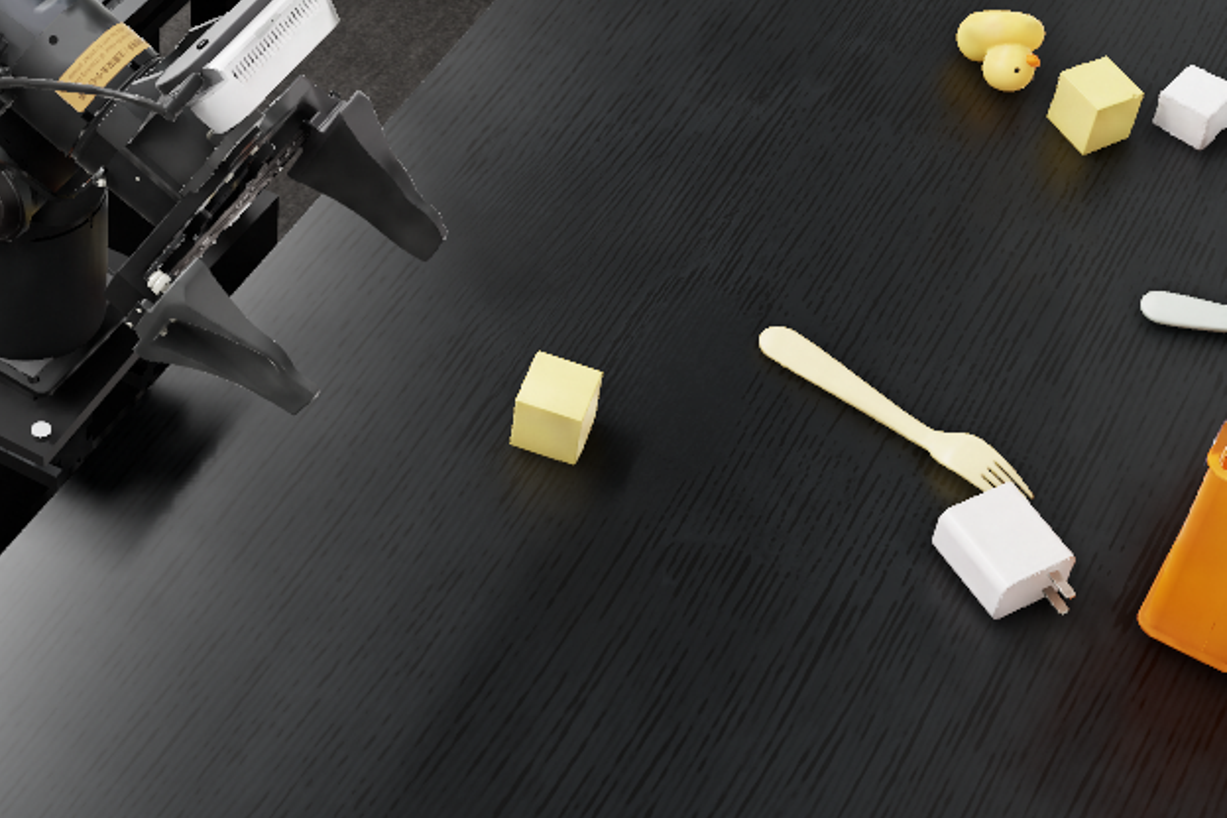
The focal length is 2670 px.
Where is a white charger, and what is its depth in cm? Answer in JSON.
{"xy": [993, 527], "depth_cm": 125.9}
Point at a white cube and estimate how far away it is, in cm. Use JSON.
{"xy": [1196, 115], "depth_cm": 147.8}
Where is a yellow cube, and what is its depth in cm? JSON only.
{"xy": [567, 421], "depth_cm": 128.1}
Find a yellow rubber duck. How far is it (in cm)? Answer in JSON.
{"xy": [988, 30], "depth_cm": 150.1}
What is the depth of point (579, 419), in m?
1.278
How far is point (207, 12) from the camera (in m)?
1.910
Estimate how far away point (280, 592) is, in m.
1.237
